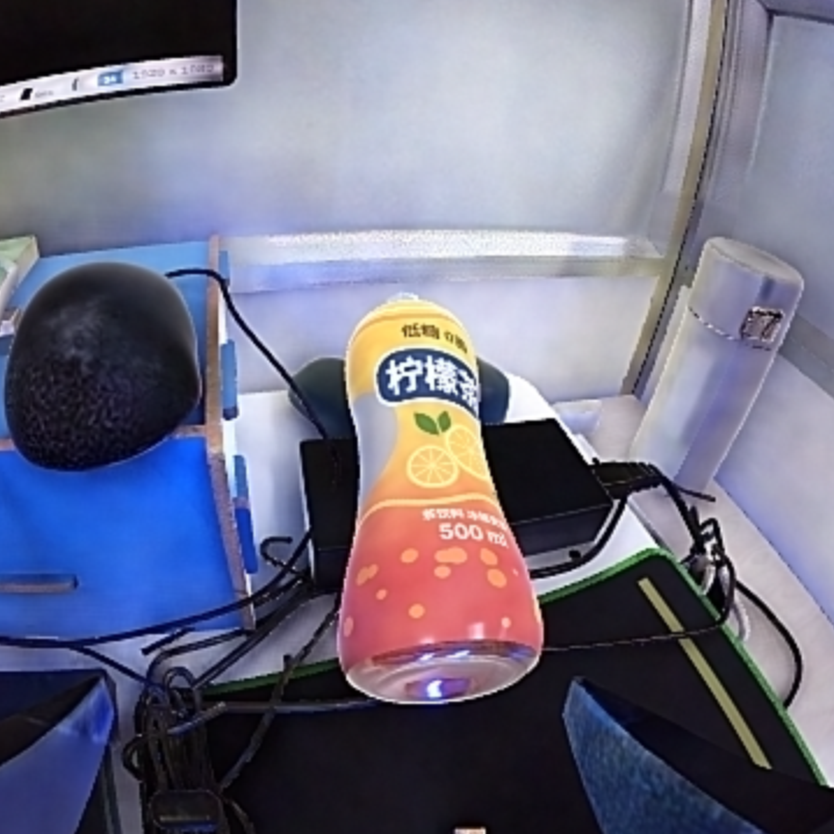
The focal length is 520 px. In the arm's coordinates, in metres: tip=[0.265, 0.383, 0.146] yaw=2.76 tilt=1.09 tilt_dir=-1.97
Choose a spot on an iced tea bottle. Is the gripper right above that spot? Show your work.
Iced tea bottle: at (442, 579)
Going straight down, the gripper lands at: (328, 806)
Gap right in the picture ≈ 0.030 m
Gap up in the picture ≈ 0.053 m
Picture right, in the arm's axes = (cos(yaw), sin(yaw)) = (cos(2.76), sin(2.76)) = (-0.928, 0.372)
Picture up, in the arm's axes = (-sin(yaw), cos(yaw)) = (-0.372, -0.928)
Move = gap right · picture right + gap up · picture up = 0.030 · (-0.928, 0.372) + 0.053 · (-0.372, -0.928) = (-0.048, -0.038) m
Goal = tip + move = (0.265, 0.383) + (-0.048, -0.038) = (0.217, 0.345) m
Length of the move = √((-0.048)² + (-0.038)²) = 0.061 m
Lined up (within 0.02 m)? 0.061 ≥ 0.02, so no
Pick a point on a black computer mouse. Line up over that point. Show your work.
Black computer mouse: at (94, 391)
Going straight down, the gripper lands at: (328, 806)
Gap right in the picture ≈ -0.068 m
Gap up in the picture ≈ 0.075 m
Picture right, in the arm's axes = (cos(yaw), sin(yaw)) = (cos(2.76), sin(2.76)) = (-0.928, 0.372)
Picture up, in the arm's axes = (-sin(yaw), cos(yaw)) = (-0.372, -0.928)
Move = gap right · picture right + gap up · picture up = -0.068 · (-0.928, 0.372) + 0.075 · (-0.372, -0.928) = (0.035, -0.095) m
Goal = tip + move = (0.265, 0.383) + (0.035, -0.095) = (0.300, 0.288) m
Length of the move = √(0.035² + (-0.095)²) = 0.101 m
Lined up already (within 0.02 m)? 0.101 ≥ 0.02, so no
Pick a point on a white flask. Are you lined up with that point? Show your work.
White flask: at (753, 296)
Going straight down, the gripper lands at: (328, 806)
Gap right in the picture ≈ 0.272 m
Gap up in the picture ≈ 0.217 m
Picture right, in the arm's axes = (cos(yaw), sin(yaw)) = (cos(2.76), sin(2.76)) = (-0.928, 0.372)
Picture up, in the arm's axes = (-sin(yaw), cos(yaw)) = (-0.372, -0.928)
Move = gap right · picture right + gap up · picture up = 0.272 · (-0.928, 0.372) + 0.217 · (-0.372, -0.928) = (-0.333, -0.100) m
Goal = tip + move = (0.265, 0.383) + (-0.333, -0.100) = (-0.068, 0.283) m
Length of the move = √((-0.333)² + (-0.100)²) = 0.348 m
Lined up (within 0.02 m)? 0.348 ≥ 0.02, so no
